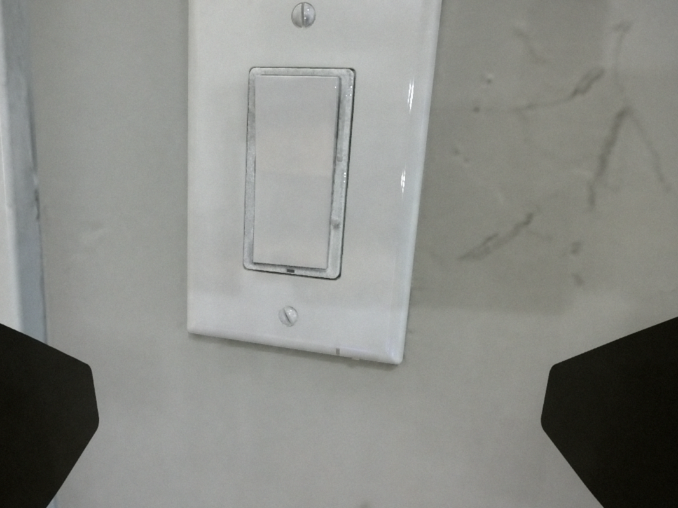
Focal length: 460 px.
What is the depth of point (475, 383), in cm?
15.7
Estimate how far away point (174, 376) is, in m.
0.185
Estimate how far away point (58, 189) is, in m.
0.182
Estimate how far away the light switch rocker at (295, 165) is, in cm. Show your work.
Real size ≈ 6.0 cm
Endpoints: (293, 266), (297, 75)
Size in the image = √((297 - 293)² + (266 - 75)²) = 191 px
Depth = focal length × real size / size in the image = 460 × 6.0 / 191 = 14.5 cm
